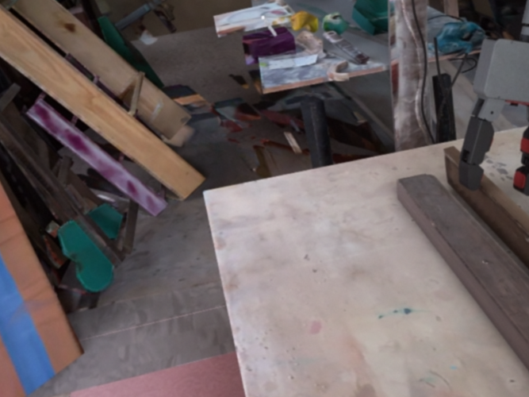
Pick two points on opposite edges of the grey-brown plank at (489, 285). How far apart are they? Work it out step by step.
Actual size ≈ 9.9 cm
Opposite edges: (473, 298), (517, 265)
Size in pixels = √((517 - 473)² + (298 - 265)²) = 55 px
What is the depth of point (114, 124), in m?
2.80
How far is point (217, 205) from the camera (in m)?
1.50
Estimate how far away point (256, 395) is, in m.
0.96
